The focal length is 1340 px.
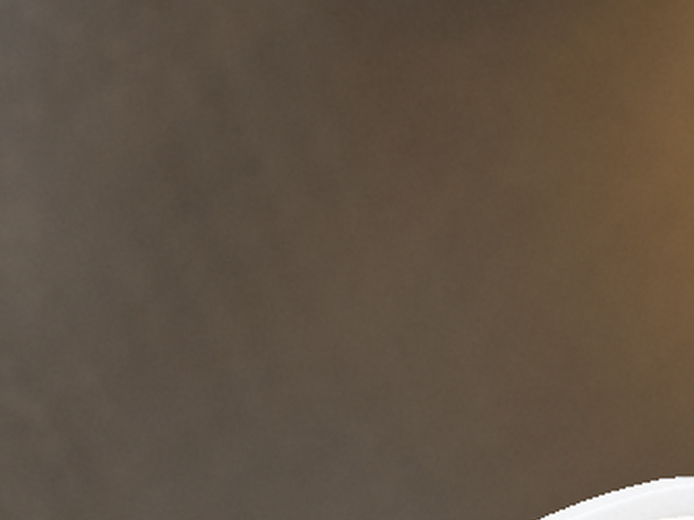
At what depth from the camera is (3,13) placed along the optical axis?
0.39 m

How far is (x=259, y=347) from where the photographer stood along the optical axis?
358mm

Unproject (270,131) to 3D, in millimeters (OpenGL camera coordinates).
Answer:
(-22, 37, -388)

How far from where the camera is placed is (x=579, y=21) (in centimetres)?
43.4

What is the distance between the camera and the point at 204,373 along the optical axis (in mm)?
351

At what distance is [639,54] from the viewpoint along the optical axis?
43.3cm

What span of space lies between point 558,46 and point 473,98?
0.127 ft

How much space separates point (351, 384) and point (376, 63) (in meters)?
0.10

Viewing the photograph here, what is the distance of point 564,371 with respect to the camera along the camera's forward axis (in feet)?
1.23

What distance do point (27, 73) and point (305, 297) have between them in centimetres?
9.8

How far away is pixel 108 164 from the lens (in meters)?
0.37

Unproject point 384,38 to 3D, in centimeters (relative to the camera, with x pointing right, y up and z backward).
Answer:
(1.2, 6.8, -41.2)

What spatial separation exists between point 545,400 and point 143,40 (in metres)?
0.15

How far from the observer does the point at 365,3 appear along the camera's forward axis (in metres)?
0.42

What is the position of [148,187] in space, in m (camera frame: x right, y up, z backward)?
(-0.054, 0.020, -0.371)

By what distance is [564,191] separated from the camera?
0.40m
